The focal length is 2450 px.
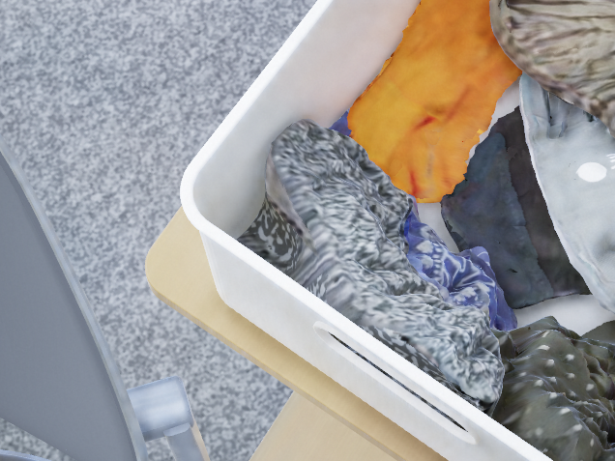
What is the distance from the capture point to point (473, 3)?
4.675ft

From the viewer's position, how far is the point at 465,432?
126.5 cm

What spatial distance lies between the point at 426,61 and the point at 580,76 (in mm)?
109

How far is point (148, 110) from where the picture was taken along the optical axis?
85.38 inches

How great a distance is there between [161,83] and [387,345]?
0.952m

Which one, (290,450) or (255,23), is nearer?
(290,450)

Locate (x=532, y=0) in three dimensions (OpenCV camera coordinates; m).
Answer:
(0.126, -0.129, 1.377)

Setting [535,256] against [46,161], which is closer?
[535,256]

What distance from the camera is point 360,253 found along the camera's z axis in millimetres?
1290

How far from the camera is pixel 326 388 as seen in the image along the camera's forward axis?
1374mm

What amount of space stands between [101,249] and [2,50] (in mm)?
210

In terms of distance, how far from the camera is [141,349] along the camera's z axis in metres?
2.102

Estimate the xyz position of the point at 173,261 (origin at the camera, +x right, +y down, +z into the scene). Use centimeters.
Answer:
(-7.7, 1.8, 140.0)

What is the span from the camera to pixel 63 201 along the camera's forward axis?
2146 mm

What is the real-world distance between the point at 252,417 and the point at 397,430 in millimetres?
723

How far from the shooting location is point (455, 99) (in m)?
1.418

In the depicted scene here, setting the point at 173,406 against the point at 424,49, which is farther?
the point at 424,49
